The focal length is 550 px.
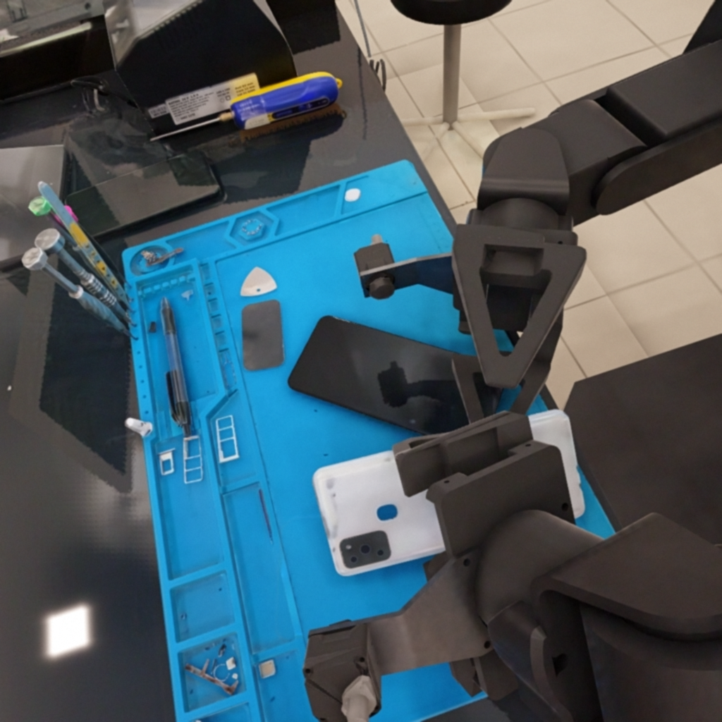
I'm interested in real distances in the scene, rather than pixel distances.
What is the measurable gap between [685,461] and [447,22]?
102.8 centimetres

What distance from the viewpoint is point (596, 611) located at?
0.174 metres

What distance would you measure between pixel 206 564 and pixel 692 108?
1.501 ft

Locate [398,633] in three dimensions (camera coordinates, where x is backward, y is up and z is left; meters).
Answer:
(-0.224, -0.110, -0.015)

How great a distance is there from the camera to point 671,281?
134.3cm

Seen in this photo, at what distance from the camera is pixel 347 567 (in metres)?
0.345

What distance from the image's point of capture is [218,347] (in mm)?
478

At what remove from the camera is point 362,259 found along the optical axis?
0.370 metres

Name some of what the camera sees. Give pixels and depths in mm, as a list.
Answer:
- black smartphone (160, 182): 584 mm
- stool (451, 15): 1210 mm
- prying card (264, 350): 472 mm

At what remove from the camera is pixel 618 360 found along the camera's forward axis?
4.122ft

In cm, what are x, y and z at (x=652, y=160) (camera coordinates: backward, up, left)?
(-36.9, 13.4, -19.4)

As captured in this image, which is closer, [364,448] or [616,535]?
[616,535]

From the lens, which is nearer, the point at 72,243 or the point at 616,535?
the point at 616,535

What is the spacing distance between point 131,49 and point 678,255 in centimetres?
131.5

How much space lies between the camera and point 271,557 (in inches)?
15.31

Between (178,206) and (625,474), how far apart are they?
2.550ft

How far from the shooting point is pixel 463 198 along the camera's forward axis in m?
1.551

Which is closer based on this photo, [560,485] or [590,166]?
[560,485]
